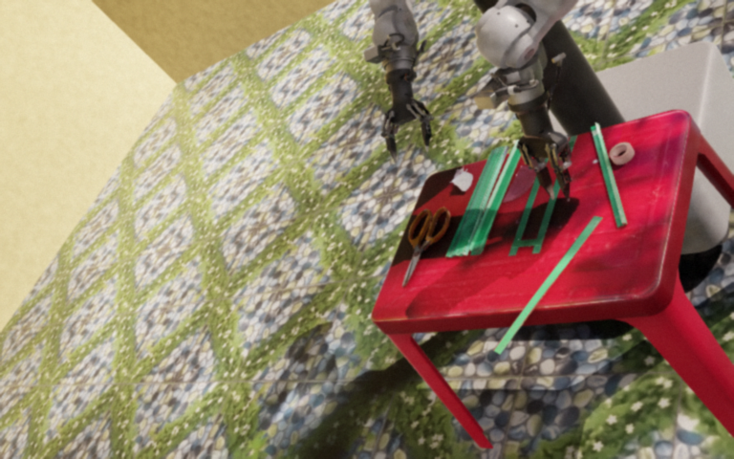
The front-to-back separation from the light green strip seen at (505,342) back to the long green strip seen at (497,200) is 27 centimeters.
The front-to-back separation from the point at (617,76) back to the point at (291,252) is 108 centimeters.
The front-to-back separation from the point at (527,313) back to the scissors seen at (417,251) is 31 centimeters.
The front-to-back separation from the point at (516,96) back to the point at (372,222) is 156 centimeters.
The camera is separated from the point at (507,30) by 115 centimeters.
